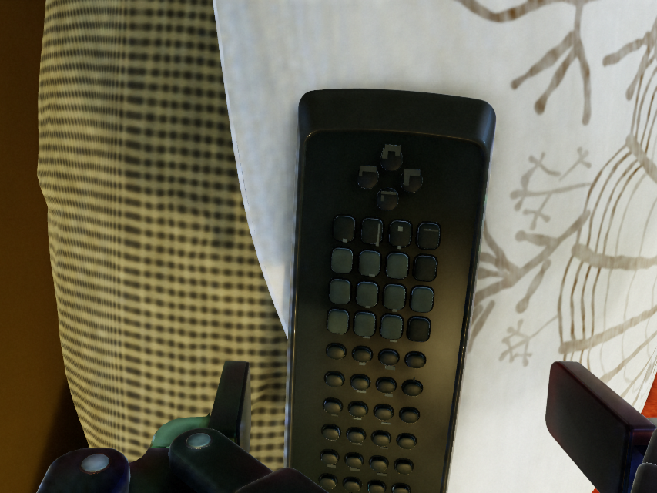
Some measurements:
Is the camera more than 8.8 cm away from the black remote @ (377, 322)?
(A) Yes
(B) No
(A) Yes
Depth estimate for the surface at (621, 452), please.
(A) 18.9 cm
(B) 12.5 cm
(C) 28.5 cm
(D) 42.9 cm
(B) 12.5 cm
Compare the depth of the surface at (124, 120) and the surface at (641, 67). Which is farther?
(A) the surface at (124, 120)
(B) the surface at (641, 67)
(A) the surface at (124, 120)
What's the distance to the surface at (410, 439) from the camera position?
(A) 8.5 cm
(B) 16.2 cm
(B) 16.2 cm
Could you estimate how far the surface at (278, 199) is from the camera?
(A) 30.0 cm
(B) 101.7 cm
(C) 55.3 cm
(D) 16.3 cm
(D) 16.3 cm
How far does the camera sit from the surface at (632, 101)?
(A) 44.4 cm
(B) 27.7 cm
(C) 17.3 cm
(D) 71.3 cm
(C) 17.3 cm
